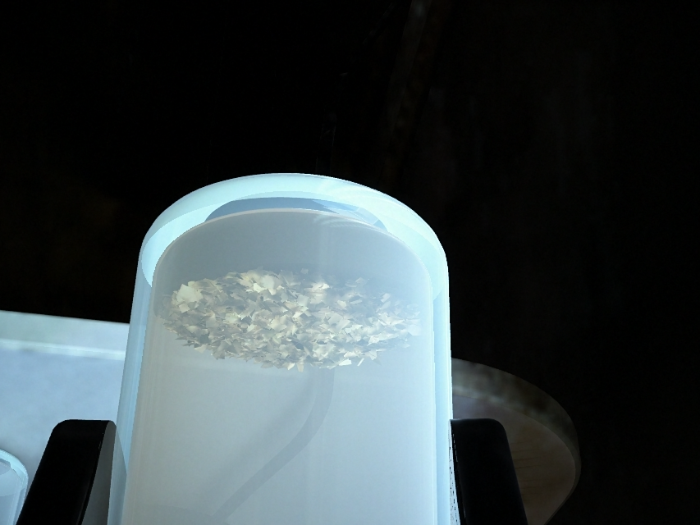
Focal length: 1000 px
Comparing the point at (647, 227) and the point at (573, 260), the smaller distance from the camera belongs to the point at (647, 227).
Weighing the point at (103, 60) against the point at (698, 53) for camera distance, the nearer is the point at (698, 53).
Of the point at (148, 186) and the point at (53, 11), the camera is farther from the point at (148, 186).
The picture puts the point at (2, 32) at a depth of 115.1cm.
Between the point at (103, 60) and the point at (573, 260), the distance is 76.8cm.
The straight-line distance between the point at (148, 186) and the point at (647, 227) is 96.5cm.
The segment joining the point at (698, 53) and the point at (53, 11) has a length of 85.2cm.
